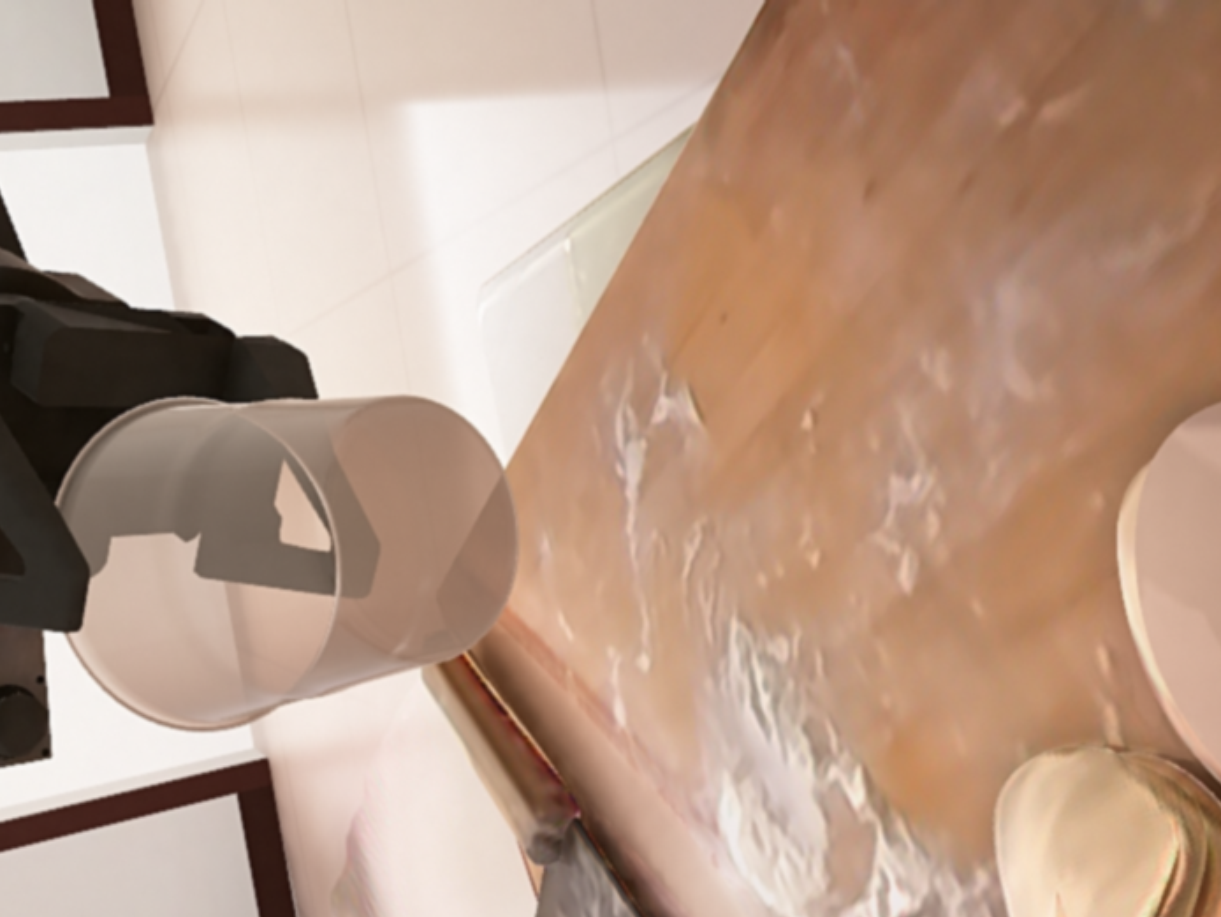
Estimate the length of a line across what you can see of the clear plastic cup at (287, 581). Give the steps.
True size ≈ 5.9 cm
Edges: (285, 399), (289, 703)
Apparent size = √((289 - 285)² + (703 - 399)²) = 304 px
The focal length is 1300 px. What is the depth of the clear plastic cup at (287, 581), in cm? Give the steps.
Depth = focal length · true size / apparent size = 1300 · 5.9 / 304 = 25.2 cm
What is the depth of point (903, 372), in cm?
30.1
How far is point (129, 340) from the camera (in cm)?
32.2
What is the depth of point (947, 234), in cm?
28.1
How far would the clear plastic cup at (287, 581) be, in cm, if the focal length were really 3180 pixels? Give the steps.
Depth = focal length · true size / apparent size = 3180 · 5.9 / 304 = 61.7 cm
